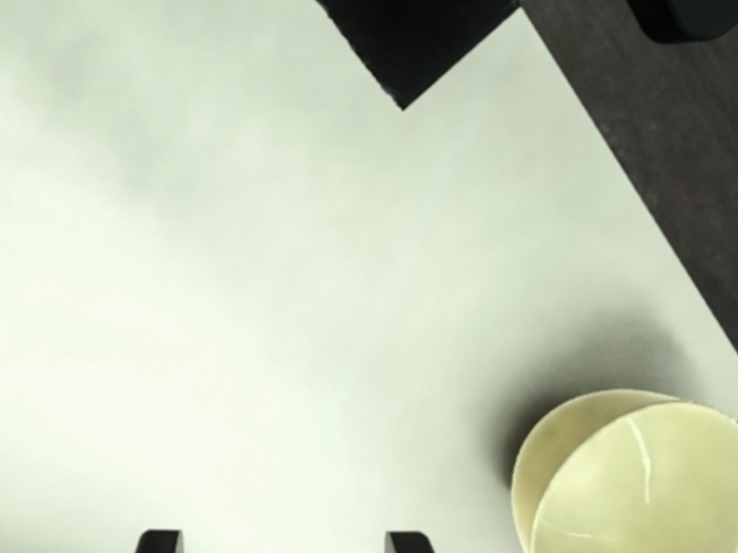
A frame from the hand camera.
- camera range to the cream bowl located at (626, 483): 250 mm
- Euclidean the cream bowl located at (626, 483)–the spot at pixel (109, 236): 212 mm
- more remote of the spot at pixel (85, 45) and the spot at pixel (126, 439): The spot at pixel (126, 439)
